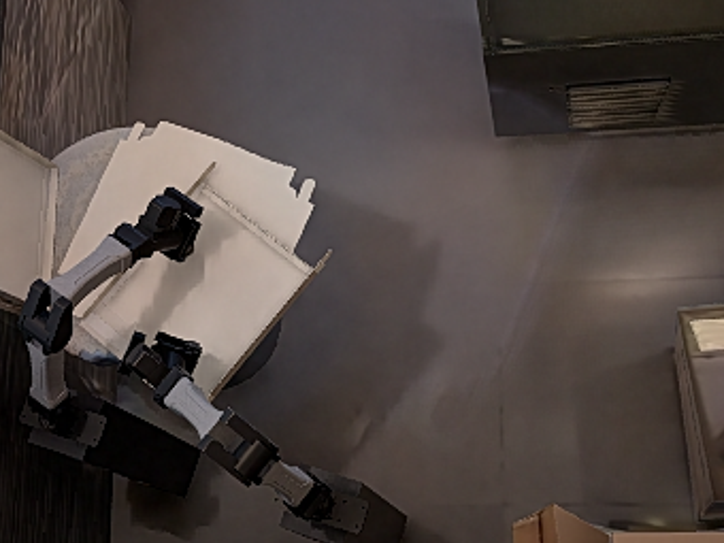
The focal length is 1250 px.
[request] Of the spot at pixel column 403, row 437 and the spot at pixel column 67, row 218, which lies nearer to the camera?
[reply] spot at pixel column 67, row 218
[request] Depth estimate for the spot at pixel column 167, row 282, please. (Unit: feet) Digits only.
[reply] 9.2
[request] what is distance of the spot at pixel column 88, row 158 to the camera
(Unit: feet) Digits only.
[reply] 9.6
[request] The spot at pixel column 239, row 26 — depth? (Unit: feet) Digits only.
[reply] 12.6
[request] Where along the depth axis is the spot at pixel column 28, row 256, counting from the camera? (Unit: feet) Digits only.
[reply] 9.2
[request] How far into the scene is the spot at pixel column 126, row 473, counting from the camera? (Unit: feet) Digits only.
[reply] 9.8
